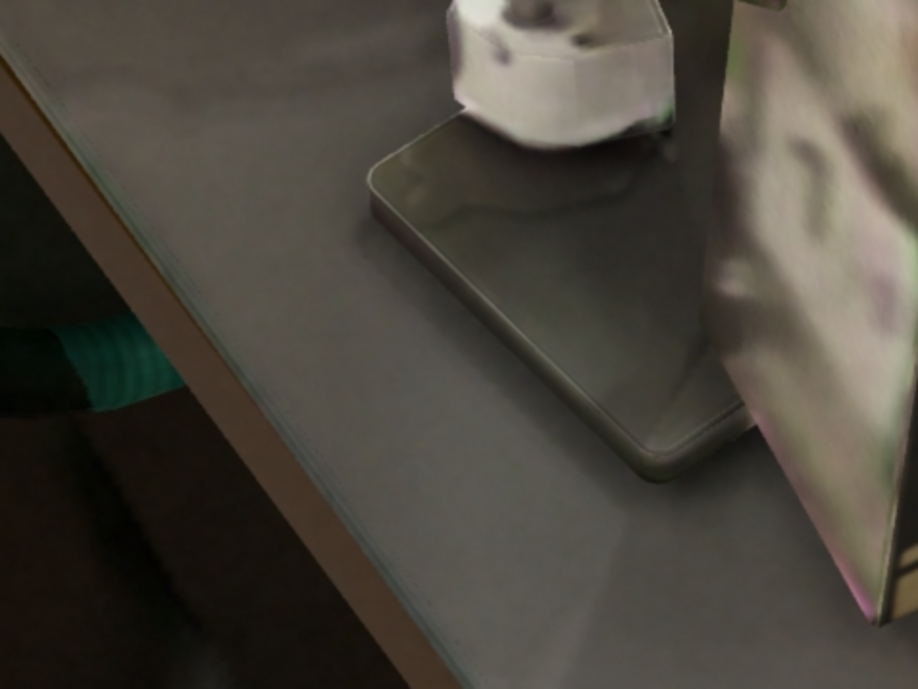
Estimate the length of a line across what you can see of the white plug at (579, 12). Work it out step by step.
True size ≈ 3.1 cm
Edges: (448, 26), (659, 5)
Size in the image = √((659 − 448)² + (26 − 5)²) = 212 px
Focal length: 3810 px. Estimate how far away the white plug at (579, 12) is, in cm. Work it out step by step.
Depth = focal length × true size ÷ size in the image = 3810 × 3.1 ÷ 212 = 55.7 cm
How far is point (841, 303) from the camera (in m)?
0.490
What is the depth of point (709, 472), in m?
0.544
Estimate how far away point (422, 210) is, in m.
0.565
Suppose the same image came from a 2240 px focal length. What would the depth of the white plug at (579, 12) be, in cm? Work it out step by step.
Depth = focal length × true size ÷ size in the image = 2240 × 3.1 ÷ 212 = 32.8 cm
